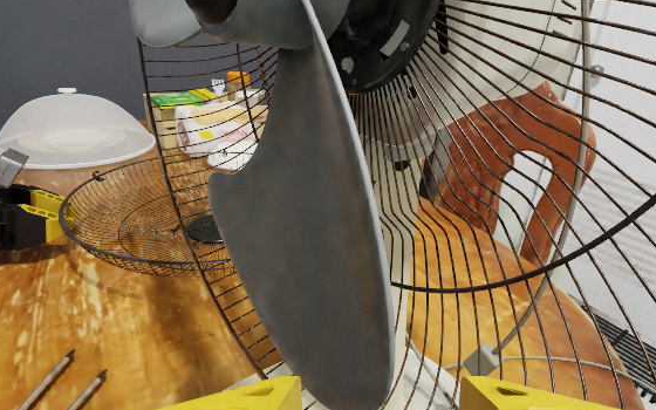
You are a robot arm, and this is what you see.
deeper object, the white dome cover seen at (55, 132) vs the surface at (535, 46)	the white dome cover seen at (55, 132)
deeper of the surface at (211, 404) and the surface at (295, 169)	the surface at (295, 169)
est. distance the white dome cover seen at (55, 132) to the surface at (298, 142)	95 cm
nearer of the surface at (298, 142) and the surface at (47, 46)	the surface at (298, 142)
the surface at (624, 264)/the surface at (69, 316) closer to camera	the surface at (69, 316)
